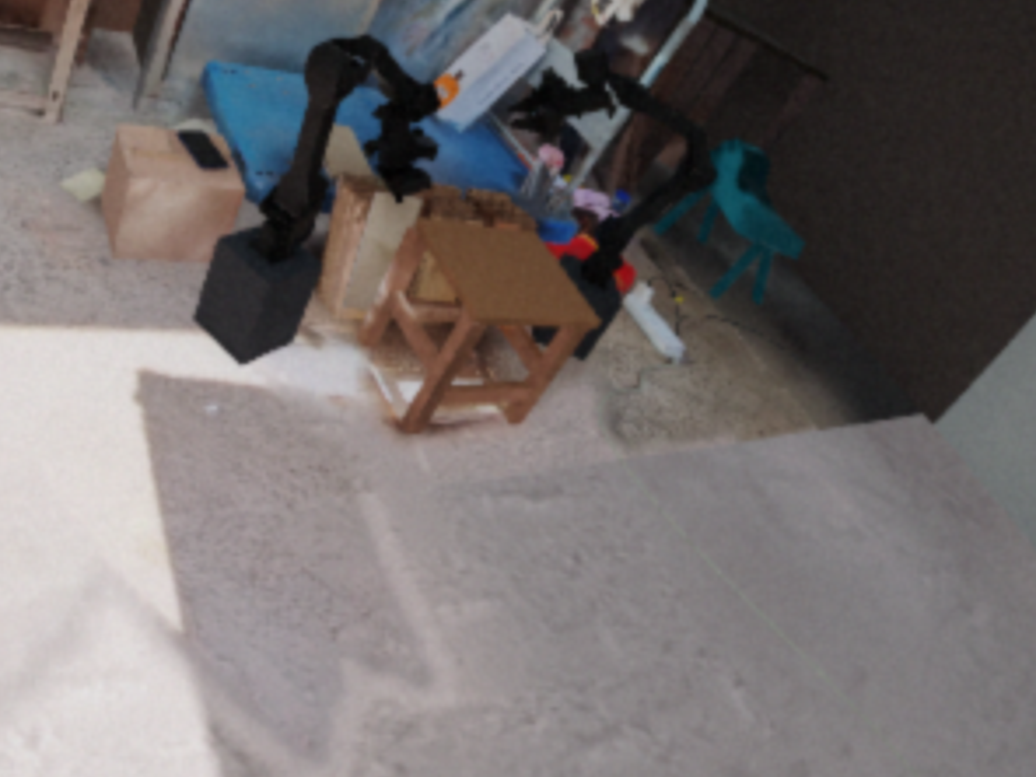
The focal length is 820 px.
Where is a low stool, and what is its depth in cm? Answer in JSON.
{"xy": [484, 257], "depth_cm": 145.6}
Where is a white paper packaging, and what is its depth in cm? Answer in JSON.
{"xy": [498, 47], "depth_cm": 204.4}
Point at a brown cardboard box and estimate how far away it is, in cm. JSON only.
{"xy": [183, 194], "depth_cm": 138.3}
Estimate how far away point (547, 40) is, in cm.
207.2
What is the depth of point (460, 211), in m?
1.674
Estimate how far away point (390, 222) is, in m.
1.564
